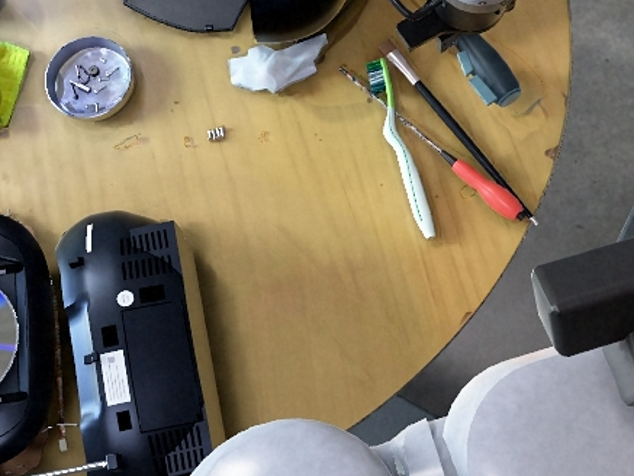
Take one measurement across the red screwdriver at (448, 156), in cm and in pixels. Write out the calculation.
Actual size ≈ 16.6 cm
Endpoints: (394, 111), (523, 219)
Apparent size = √((523 - 394)² + (219 - 111)²) = 168 px
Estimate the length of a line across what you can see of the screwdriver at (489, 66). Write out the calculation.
Actual size ≈ 4.1 cm
Endpoints: (468, 81), (503, 58)
Apparent size = √((503 - 468)² + (81 - 58)²) = 42 px
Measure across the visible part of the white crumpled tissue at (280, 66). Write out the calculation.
Actual size ≈ 8.8 cm
Endpoints: (230, 76), (315, 60)
Apparent size = √((315 - 230)² + (76 - 60)²) = 86 px
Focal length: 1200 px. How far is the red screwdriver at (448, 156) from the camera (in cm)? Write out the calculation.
Distance from the camera = focal length × actual size / apparent size = 1200 × 16.6 / 168 = 118.6 cm
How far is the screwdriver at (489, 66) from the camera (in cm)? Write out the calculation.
Distance from the camera = focal length × actual size / apparent size = 1200 × 4.1 / 42 = 117.1 cm
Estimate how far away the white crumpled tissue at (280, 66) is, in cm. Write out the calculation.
Distance from the camera = focal length × actual size / apparent size = 1200 × 8.8 / 86 = 122.8 cm
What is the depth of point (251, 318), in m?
1.13
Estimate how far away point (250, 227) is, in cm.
116.3
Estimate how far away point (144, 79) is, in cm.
121.8
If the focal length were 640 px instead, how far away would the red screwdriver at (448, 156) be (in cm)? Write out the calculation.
Distance from the camera = focal length × actual size / apparent size = 640 × 16.6 / 168 = 63.2 cm
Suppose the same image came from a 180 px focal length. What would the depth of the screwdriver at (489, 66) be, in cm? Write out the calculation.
Distance from the camera = focal length × actual size / apparent size = 180 × 4.1 / 42 = 17.6 cm
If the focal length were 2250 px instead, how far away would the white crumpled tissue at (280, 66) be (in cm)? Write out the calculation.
Distance from the camera = focal length × actual size / apparent size = 2250 × 8.8 / 86 = 230.2 cm
